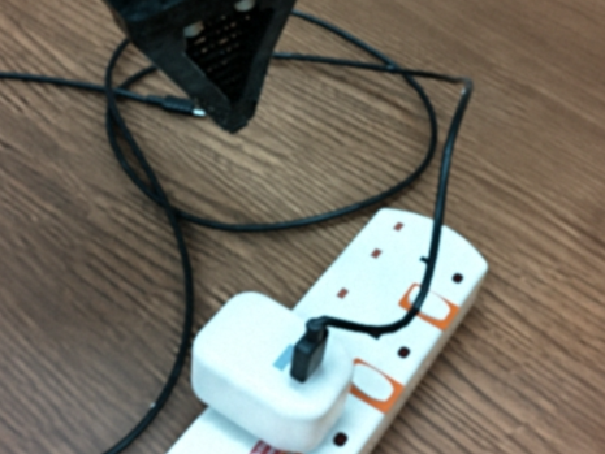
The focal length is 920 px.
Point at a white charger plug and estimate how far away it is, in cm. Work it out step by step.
Pixel: (249, 370)
Endpoints: (205, 327), (339, 415)
Size in the image = sqrt((339 - 205)^2 + (415 - 327)^2) = 160 px
Actual size: about 6.2 cm
Depth = focal length * actual size / size in the image = 920 * 6.2 / 160 = 35.6 cm
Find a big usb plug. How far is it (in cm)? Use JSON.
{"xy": [315, 350], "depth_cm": 33.3}
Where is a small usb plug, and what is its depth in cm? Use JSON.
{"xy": [184, 109], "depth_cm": 53.0}
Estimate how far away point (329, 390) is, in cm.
34.6
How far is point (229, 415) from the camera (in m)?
0.363
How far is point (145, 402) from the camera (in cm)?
40.3
